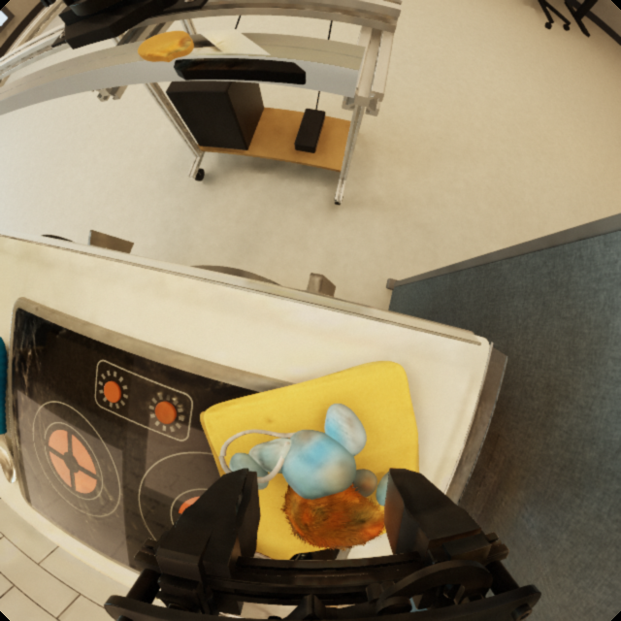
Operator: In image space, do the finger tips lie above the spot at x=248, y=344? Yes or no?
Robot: no
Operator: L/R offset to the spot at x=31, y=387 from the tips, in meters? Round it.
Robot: left by 0.21 m
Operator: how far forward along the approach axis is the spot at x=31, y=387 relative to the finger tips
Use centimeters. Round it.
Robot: 5 cm
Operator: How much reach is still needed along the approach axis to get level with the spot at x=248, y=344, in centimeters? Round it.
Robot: 5 cm
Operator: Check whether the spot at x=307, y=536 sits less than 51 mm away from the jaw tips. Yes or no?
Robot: yes
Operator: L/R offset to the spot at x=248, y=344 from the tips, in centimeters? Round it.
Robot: left by 4 cm
